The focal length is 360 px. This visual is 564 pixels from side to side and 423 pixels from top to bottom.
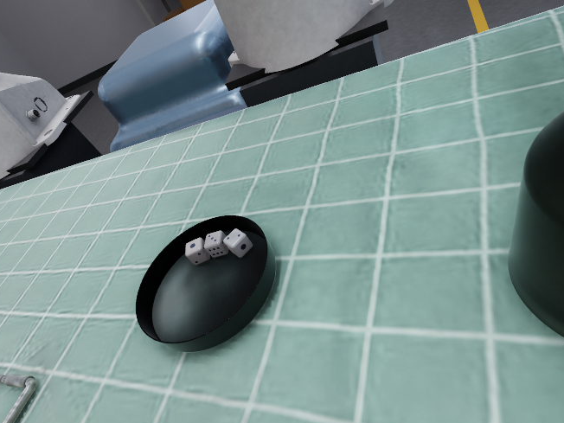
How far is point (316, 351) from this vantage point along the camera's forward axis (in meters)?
0.155

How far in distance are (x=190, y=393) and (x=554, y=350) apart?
0.148 m

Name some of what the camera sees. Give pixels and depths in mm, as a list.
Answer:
- black round tray (192, 317): 195 mm

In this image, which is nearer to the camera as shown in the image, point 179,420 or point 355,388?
point 355,388

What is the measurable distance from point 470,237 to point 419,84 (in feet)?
0.465

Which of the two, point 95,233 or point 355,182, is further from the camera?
point 95,233

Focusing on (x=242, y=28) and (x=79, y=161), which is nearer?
(x=242, y=28)

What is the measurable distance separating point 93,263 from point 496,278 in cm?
26.9

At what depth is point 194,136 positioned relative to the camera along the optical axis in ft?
1.190

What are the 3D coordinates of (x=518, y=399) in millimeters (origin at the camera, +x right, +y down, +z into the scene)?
(77, 62, 116)

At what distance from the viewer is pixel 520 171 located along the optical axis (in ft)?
0.586

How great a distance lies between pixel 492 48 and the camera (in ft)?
0.847

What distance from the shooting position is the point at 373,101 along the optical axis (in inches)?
10.77

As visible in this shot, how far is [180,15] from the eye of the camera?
0.643 m

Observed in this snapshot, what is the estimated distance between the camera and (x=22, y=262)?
0.331m

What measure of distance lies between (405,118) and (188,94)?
0.393 meters

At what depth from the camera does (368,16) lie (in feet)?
1.200

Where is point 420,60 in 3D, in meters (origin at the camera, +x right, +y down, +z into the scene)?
(0.104, -0.112, 0.286)
